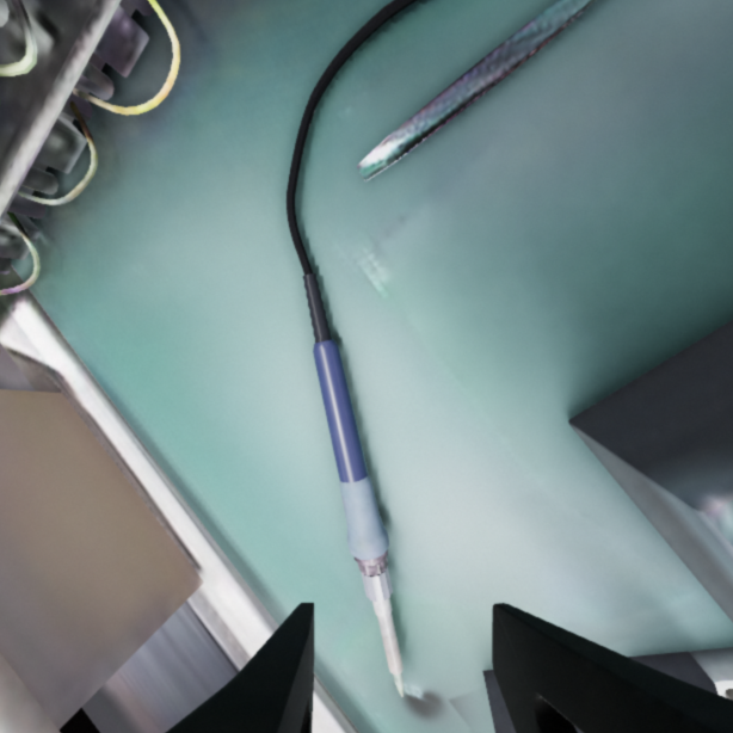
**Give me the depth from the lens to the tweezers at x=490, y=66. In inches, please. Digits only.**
6.3

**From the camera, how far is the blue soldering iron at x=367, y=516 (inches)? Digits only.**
7.2

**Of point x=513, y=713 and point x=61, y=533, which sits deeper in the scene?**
point x=61, y=533

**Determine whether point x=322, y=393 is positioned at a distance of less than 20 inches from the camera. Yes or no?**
Yes

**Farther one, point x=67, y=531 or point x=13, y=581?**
point x=67, y=531

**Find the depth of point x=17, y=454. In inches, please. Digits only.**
6.9

